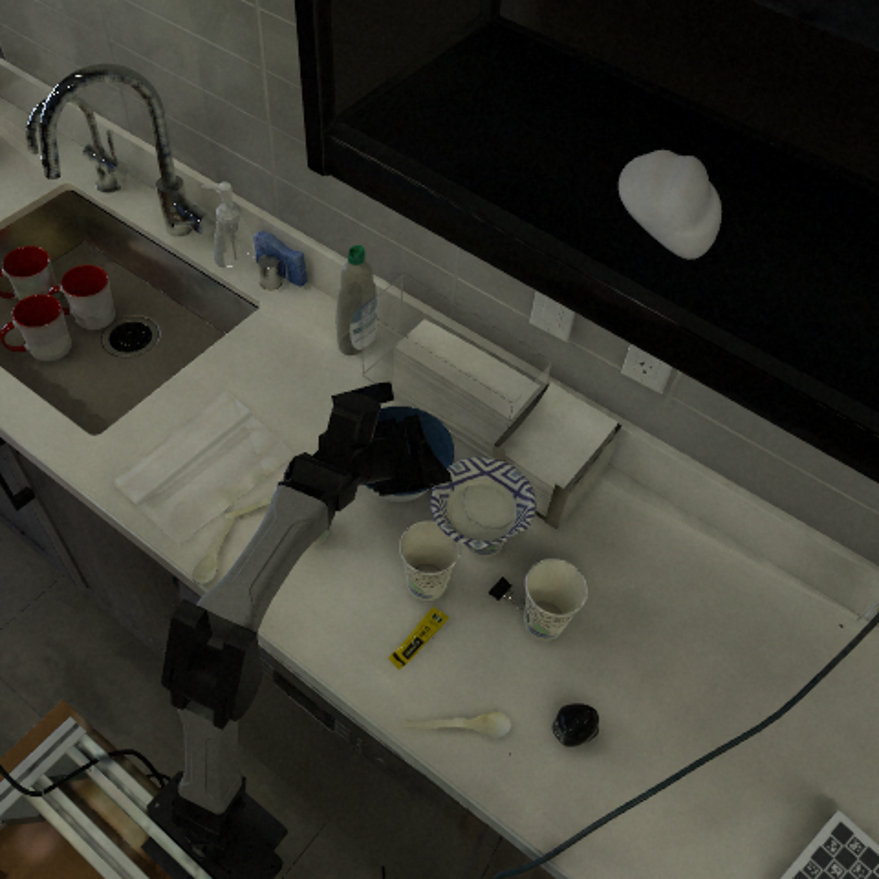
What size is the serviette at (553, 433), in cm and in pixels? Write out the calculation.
True span: about 12.4 cm
Opposite edges: (529, 414), (587, 460)
Span in the image = sqrt((587 - 529)^2 + (460 - 414)^2) = 74 px
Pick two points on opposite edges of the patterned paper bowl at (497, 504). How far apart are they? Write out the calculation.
True span: about 15.1 cm
Opposite edges: (437, 523), (527, 478)
Span in the image = sqrt((527 - 437)^2 + (523 - 478)^2) = 101 px
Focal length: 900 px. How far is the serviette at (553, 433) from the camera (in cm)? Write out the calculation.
Distance = focal length * true span / span in the image = 900 * 12.4 / 74 = 150.8 cm
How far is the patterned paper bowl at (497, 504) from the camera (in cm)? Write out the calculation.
Distance = focal length * true span / span in the image = 900 * 15.1 / 101 = 134.6 cm
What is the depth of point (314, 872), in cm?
192.2
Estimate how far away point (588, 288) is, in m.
0.855
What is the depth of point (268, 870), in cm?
121.3
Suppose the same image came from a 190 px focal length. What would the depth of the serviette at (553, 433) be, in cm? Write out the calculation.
Distance = focal length * true span / span in the image = 190 * 12.4 / 74 = 31.8 cm
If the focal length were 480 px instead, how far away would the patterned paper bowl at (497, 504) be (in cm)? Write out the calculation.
Distance = focal length * true span / span in the image = 480 * 15.1 / 101 = 71.8 cm
